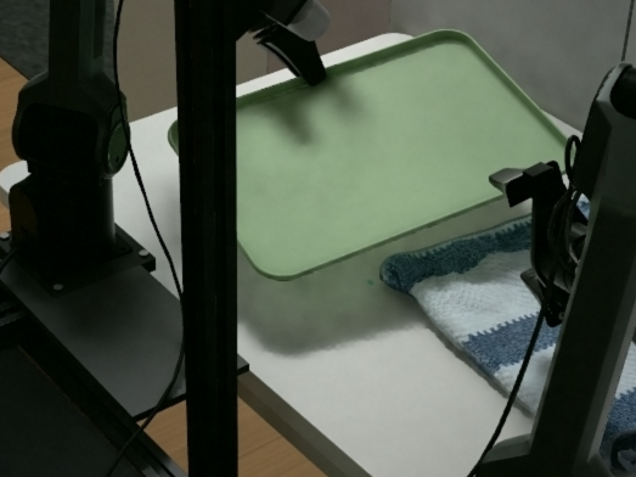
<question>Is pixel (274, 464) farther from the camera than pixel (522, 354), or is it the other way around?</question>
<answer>The farther one is pixel (274, 464).</answer>
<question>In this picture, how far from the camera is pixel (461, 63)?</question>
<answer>It's 1.66 meters away.</answer>
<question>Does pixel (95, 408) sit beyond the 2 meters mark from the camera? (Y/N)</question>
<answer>N</answer>
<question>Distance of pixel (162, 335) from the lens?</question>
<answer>Somewhere near 1.35 meters.</answer>
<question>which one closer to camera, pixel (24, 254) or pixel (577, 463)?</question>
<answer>It's pixel (577, 463).</answer>
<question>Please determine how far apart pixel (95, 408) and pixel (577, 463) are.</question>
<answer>0.53 meters or so.</answer>
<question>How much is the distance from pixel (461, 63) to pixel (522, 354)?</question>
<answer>Roughly 0.39 meters.</answer>
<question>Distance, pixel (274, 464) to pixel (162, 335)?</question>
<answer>Somewhere around 1.07 meters.</answer>
